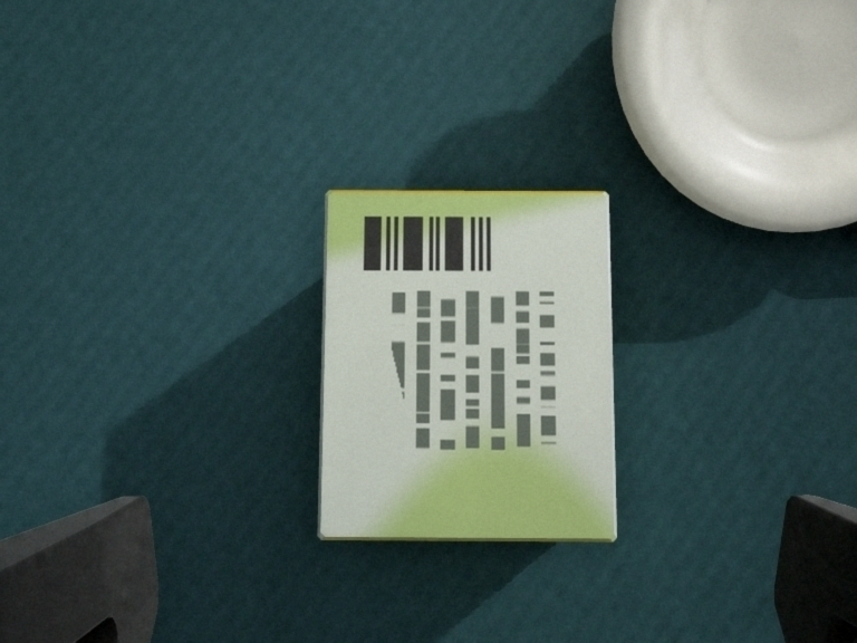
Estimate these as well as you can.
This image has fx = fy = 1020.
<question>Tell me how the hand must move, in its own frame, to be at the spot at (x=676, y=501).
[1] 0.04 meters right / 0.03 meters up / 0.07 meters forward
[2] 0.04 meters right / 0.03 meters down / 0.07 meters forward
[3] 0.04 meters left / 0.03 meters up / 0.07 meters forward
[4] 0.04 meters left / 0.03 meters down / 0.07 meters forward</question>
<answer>[2] 0.04 meters right / 0.03 meters down / 0.07 meters forward</answer>
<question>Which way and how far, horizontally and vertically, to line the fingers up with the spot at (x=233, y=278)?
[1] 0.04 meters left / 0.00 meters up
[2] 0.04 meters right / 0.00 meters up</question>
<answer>[1] 0.04 meters left / 0.00 meters up</answer>
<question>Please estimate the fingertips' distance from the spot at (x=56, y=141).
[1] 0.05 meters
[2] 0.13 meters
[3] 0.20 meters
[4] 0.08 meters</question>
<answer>[2] 0.13 meters</answer>
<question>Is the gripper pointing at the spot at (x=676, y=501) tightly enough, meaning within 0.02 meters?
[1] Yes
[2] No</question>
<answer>[2] No</answer>
